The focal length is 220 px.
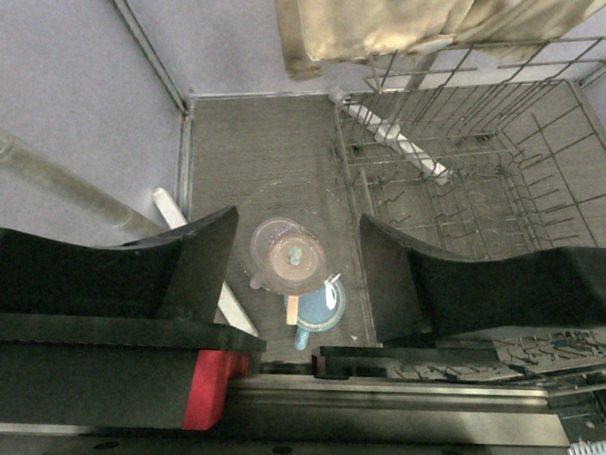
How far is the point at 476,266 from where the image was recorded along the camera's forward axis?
56 mm

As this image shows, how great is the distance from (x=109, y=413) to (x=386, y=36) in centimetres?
42.0

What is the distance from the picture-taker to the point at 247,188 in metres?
0.505

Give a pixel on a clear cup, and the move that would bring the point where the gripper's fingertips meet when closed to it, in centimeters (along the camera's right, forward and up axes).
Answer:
(281, 256), offset (-1.9, 8.1, -4.2)

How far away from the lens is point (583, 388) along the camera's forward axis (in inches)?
10.67

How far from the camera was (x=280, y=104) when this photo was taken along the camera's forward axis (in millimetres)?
577

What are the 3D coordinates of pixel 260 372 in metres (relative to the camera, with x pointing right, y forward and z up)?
(-0.019, 0.096, -0.064)

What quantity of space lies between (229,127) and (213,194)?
185 mm

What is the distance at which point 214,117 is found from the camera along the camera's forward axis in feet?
1.828

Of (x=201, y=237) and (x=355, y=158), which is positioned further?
(x=355, y=158)

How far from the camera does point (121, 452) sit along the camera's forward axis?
0.023m

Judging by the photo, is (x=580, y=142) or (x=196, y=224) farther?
(x=580, y=142)

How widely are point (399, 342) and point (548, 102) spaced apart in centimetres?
93.1

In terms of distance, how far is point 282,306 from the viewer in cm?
43.5

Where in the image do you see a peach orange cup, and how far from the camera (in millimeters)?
(290, 313), 297 millimeters

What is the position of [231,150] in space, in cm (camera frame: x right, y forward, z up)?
(-17.5, 53.2, 18.8)

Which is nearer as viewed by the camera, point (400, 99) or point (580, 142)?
point (400, 99)

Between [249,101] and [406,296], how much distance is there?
63.6 centimetres

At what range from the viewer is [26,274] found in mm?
38

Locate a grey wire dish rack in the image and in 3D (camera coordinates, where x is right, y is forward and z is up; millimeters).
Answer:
(339, 146), at (64, 384, 143)
